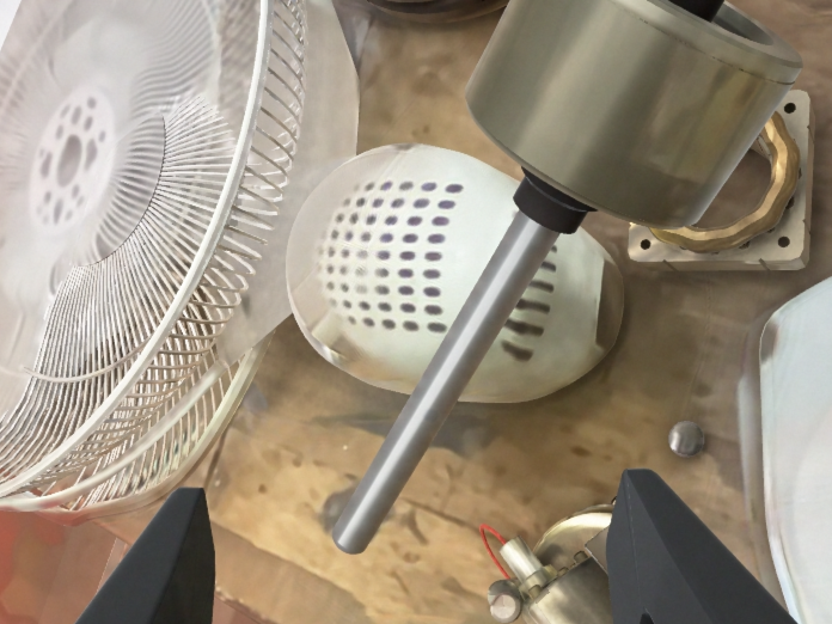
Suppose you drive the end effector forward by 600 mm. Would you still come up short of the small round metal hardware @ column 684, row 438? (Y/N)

N

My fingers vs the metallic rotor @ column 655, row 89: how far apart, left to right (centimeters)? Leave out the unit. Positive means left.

-3.3

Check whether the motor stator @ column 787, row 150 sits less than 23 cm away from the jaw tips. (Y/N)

N

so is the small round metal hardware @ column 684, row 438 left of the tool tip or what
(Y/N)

N

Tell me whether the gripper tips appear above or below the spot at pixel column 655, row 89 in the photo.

below

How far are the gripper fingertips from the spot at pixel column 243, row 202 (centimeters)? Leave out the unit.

41.8

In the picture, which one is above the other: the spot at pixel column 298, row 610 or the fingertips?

the fingertips

